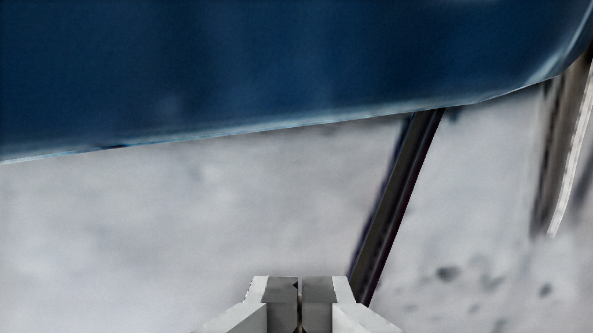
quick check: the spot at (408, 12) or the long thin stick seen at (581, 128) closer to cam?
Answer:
the spot at (408, 12)
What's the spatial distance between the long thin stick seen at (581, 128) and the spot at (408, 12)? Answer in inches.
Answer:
3.2 inches
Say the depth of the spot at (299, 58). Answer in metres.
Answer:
0.060 metres
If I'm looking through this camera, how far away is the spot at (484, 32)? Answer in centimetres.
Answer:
7.1 centimetres
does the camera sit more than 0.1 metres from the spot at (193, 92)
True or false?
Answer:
false
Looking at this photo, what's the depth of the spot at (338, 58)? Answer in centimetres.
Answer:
6.3 centimetres
